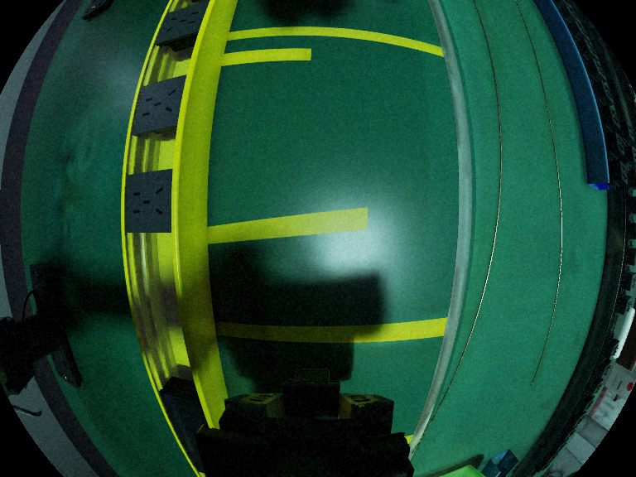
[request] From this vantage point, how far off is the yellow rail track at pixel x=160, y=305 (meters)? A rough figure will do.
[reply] 0.18 meters.
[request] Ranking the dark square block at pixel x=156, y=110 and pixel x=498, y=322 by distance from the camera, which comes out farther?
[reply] Pixel x=498, y=322.
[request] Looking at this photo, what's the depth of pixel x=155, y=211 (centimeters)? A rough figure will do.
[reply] 14 centimeters.
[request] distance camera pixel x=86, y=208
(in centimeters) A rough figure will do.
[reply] 18 centimeters.
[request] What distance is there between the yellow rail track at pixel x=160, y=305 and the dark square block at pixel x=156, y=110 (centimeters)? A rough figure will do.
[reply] 17 centimeters.
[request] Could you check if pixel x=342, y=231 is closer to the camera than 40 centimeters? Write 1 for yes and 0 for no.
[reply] 1
